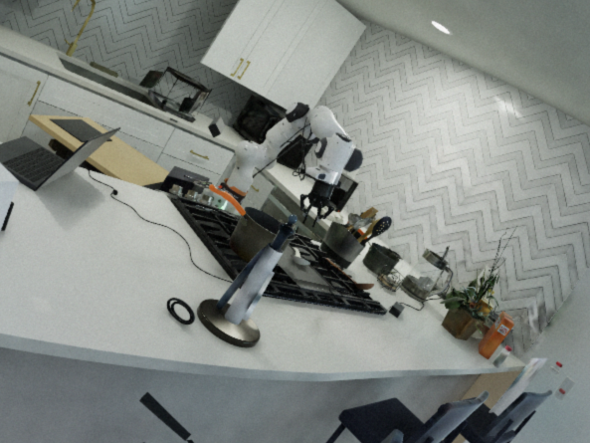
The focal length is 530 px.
The range offset of the surface at (546,301) beyond the open laptop at (32,162) is 1.27 m.
The range offset of the surface at (134,126) beyond the surface at (310,355) is 1.78 m.
The range offset of the surface at (522,177) beyond the surface at (382,410) is 1.06 m.
In camera coordinates, the surface at (93,111) has a depth of 2.95 m.
The image puts the surface at (556,300) at a depth of 2.64 m.
Straight-line distance, the surface at (93,111) to the open laptop at (32,162): 1.67 m.
The Euclidean distance from the surface at (556,300) to the surface at (546,301) measures 0.06 m.
